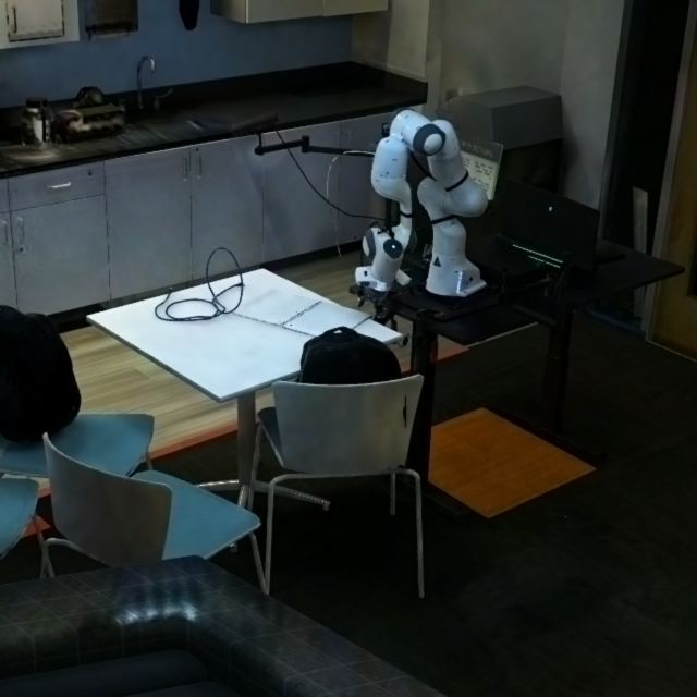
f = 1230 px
What distance is the laptop at pixel (x=564, y=225) from the camera at? Reply in plain English. 4.38 m or so.
Which has the lower depth value, pixel (x=329, y=465) or the chair at pixel (x=88, y=506)? Reply in plain English. The chair at pixel (x=88, y=506) is in front.
Pixel (x=426, y=151) — depth? Reply in plain English. That's 3.87 m.
Need depth of the spiral notebook at pixel (x=266, y=307) from the camera. Reply in plain English. Approximately 4.28 m.
Tell me the distance between the chair at pixel (x=88, y=506) and the laptop at pixel (x=564, y=225). Reply in plain English. Close to 2.04 m.
please estimate depth for pixel (x=75, y=280)
Reply in plain English. Around 5.66 m.
For this image, determine the depth of pixel (x=247, y=403). Reply in plain English. 4.24 m.
What's the depth of pixel (x=398, y=279) in this frame? Reply in plain English. I'd say 4.15 m.
